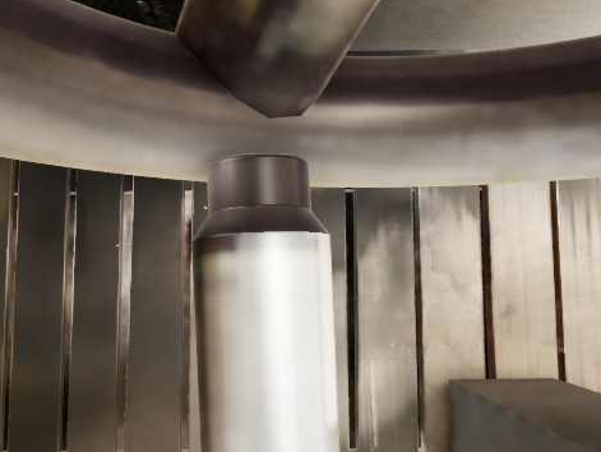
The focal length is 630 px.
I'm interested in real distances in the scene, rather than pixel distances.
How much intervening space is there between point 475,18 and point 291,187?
2.740 ft

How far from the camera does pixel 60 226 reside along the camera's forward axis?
2.797 feet

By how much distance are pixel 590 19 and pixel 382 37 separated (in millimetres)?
266

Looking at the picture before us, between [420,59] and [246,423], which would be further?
[420,59]

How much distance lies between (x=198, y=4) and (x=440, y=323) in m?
0.837

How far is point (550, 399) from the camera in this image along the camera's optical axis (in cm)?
71.2

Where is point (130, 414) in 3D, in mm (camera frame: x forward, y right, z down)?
(835, -230, 254)

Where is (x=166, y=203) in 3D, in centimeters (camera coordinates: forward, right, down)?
(86.4, -18.8, -3.1)

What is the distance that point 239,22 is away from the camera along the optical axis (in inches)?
2.58

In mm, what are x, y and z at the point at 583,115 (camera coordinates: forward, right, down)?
(76, 33, -13)

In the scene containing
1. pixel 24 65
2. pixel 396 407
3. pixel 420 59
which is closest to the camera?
pixel 24 65

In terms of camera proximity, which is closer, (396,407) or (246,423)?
(246,423)

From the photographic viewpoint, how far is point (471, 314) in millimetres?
869

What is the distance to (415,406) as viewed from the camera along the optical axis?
85.1 cm

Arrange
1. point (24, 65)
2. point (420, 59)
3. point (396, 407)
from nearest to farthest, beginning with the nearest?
point (24, 65), point (420, 59), point (396, 407)

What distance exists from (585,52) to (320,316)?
1.77 inches

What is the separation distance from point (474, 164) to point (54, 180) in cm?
86.1

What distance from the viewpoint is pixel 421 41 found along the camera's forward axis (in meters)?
0.901

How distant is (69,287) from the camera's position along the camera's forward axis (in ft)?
2.883

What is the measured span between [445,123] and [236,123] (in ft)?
0.086

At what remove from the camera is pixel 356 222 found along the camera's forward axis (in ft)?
2.853

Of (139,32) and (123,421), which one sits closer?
(139,32)

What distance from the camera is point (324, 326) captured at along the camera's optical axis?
0.067m
